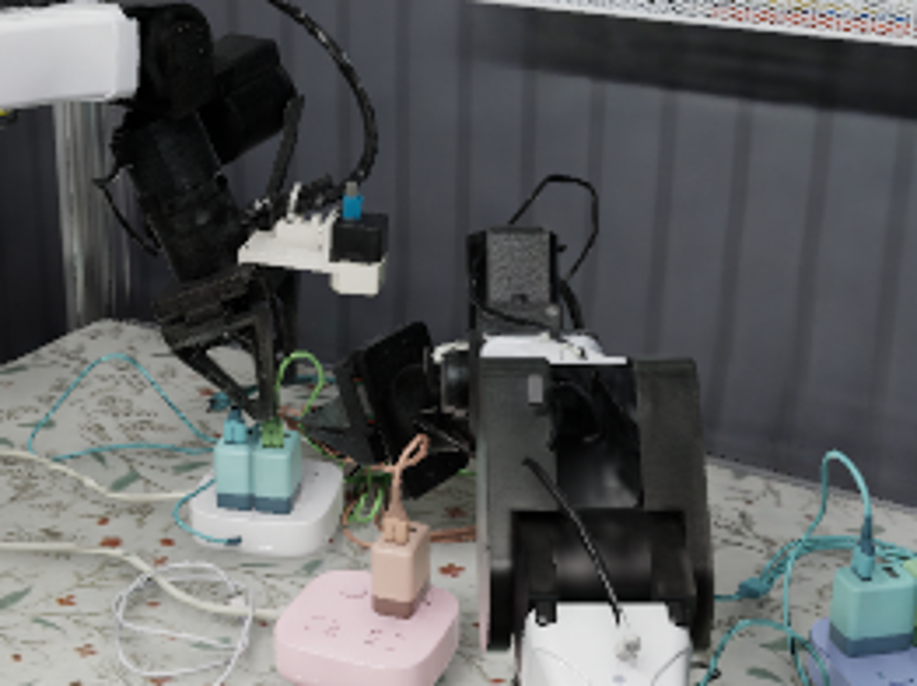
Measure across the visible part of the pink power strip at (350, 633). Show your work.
Physical size ≈ 10.6 cm
Edge pixels: (276, 618), (451, 655)
Size in pixels = √((451 − 276)² + (655 − 618)²) = 179 px
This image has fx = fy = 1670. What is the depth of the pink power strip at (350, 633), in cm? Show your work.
Depth = focal length × physical size ÷ size in pixels = 1670 × 10.6 ÷ 179 = 98.9 cm
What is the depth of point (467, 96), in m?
1.327
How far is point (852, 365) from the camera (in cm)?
120.4
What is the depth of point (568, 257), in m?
1.316
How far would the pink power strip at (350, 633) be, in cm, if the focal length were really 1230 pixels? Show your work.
Depth = focal length × physical size ÷ size in pixels = 1230 × 10.6 ÷ 179 = 72.8 cm
